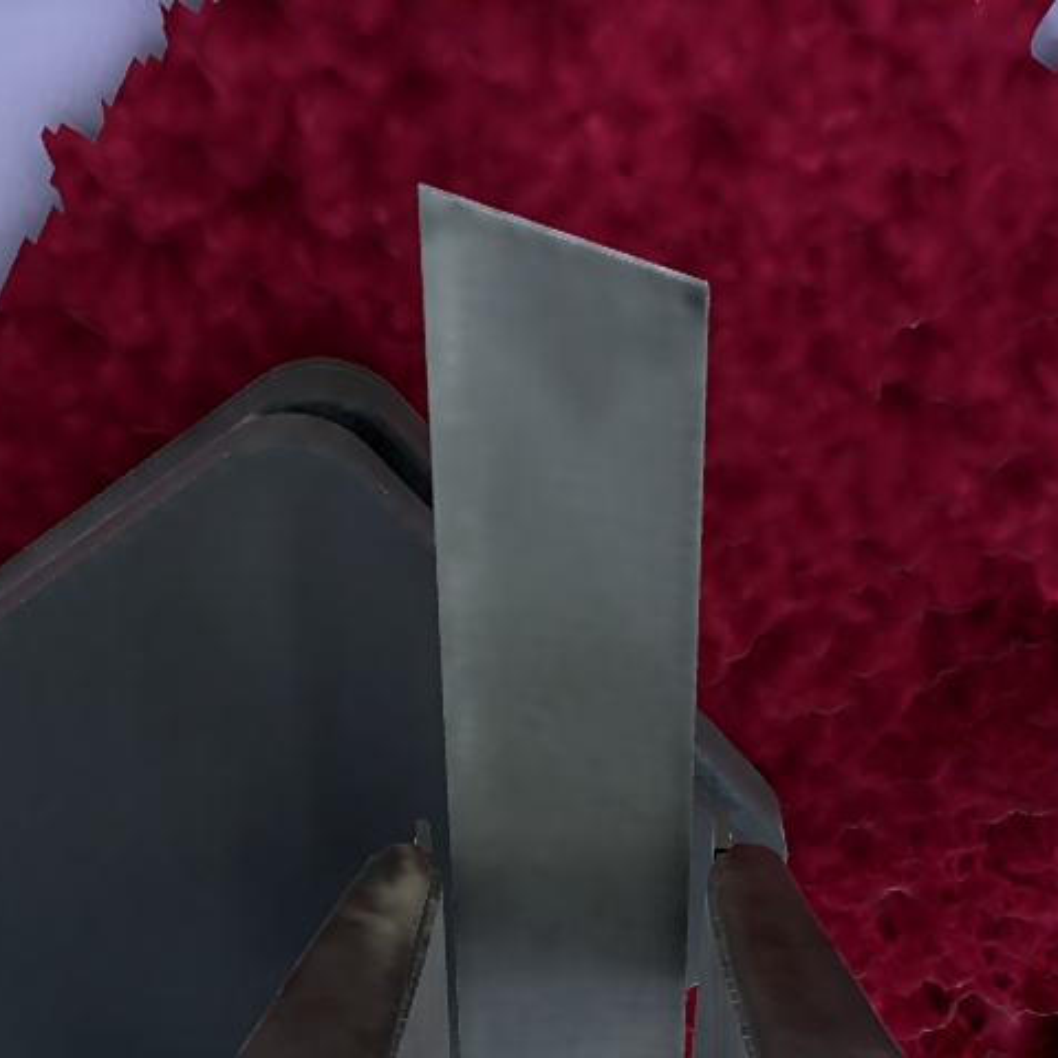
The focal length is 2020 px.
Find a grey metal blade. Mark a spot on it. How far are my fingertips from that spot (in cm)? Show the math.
Where the fingertips would meet: at (571, 912), depth ≈ 13.4 cm
Grey metal blade: at (547, 699), depth ≈ 12.3 cm
Forward = object depth - fingertip depth = 12.3 - 13.4 = -1.1 cm
Right of the fingertips ≈ -0.2 cm
Down from the fingertips ≈ -1.5 cm
Distance = √(forward² + right² + down²) = √((-1.1)² + (-0.2)² + (-1.5)²) = 1.9 cm
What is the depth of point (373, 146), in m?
0.160
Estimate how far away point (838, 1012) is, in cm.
10.6
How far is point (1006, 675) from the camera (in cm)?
19.1
